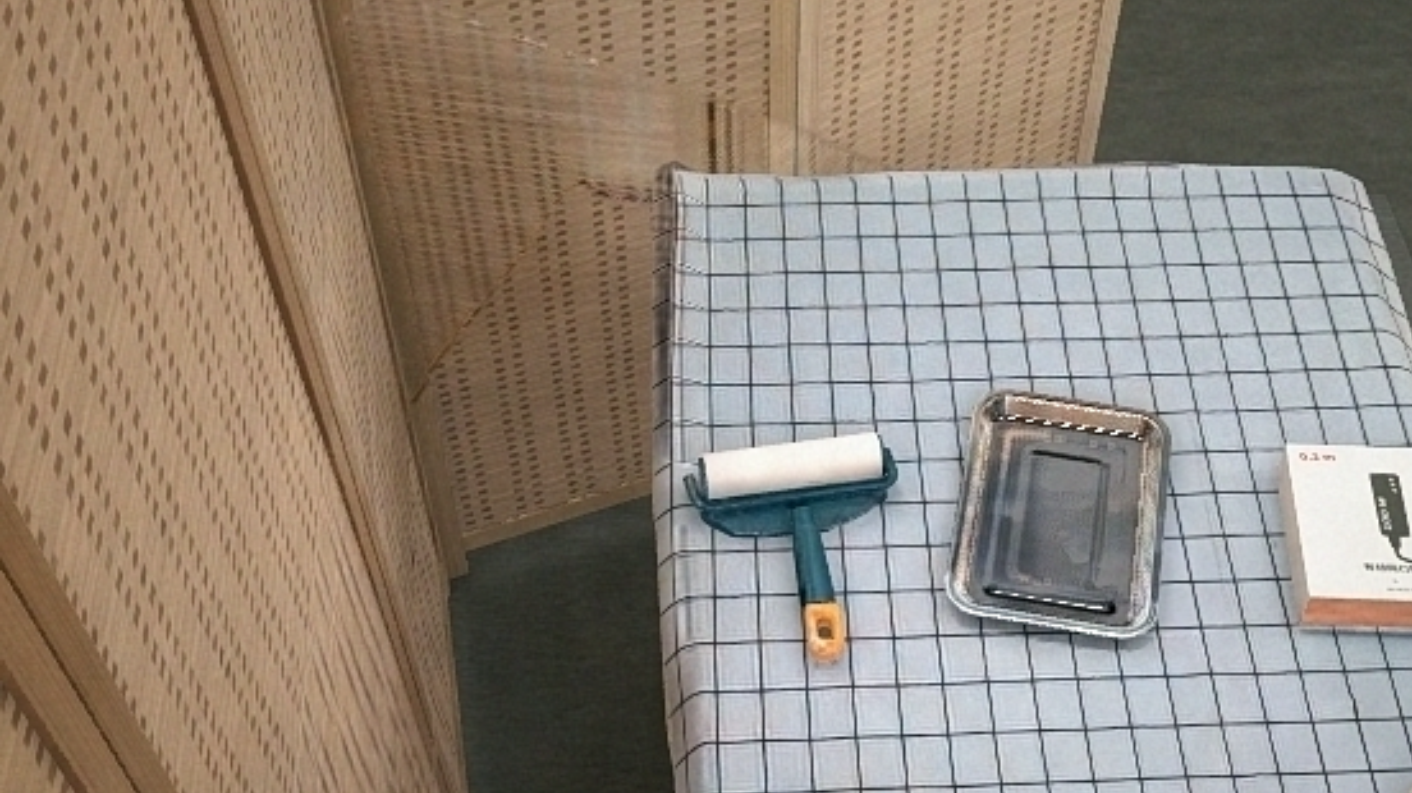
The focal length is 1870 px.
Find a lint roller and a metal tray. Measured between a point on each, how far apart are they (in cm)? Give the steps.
Lint roller: pixel (766, 507), depth ≈ 165.6 cm
Metal tray: pixel (1055, 553), depth ≈ 165.1 cm
Offset across the image ≈ 25.9 cm
Depth offset = 165.6 − 165.1 = 0.5 cm
Straight-line distance = √(offset across the image² + depth offset²) = √(25.9² + 0.5²) = 25.9 cm
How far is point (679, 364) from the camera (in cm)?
176.2
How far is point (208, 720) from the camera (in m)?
1.096
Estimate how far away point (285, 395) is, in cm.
134.4
